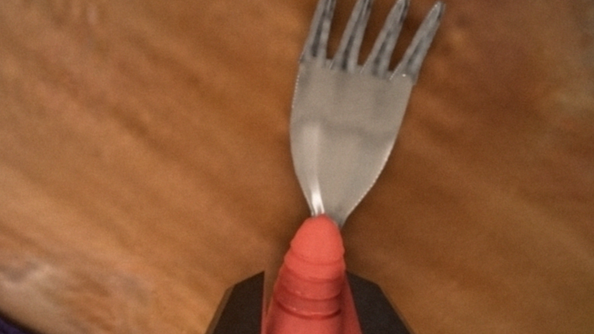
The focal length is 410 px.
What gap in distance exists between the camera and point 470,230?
0.375 ft

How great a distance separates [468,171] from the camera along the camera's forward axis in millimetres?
108

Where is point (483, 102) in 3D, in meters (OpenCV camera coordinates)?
(0.045, -0.016, 0.101)

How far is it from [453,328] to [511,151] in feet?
0.189

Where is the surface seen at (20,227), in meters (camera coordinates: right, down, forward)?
(-0.072, 0.016, 0.104)

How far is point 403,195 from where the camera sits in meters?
0.109

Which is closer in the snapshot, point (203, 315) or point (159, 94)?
point (159, 94)

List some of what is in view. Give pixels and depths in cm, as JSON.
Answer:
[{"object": "fork", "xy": [350, 95], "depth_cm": 9.7}]

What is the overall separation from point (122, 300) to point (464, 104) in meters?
0.106

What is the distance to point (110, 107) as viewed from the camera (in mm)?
94

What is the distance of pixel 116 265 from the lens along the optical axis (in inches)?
4.33

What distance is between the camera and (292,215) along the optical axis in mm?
109

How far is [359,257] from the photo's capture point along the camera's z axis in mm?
115

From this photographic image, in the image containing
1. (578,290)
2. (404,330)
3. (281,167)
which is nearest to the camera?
(404,330)

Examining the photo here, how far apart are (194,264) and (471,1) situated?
95mm

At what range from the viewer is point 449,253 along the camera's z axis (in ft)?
0.383

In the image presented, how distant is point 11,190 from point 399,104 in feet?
0.324

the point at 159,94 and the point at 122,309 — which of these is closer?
the point at 159,94
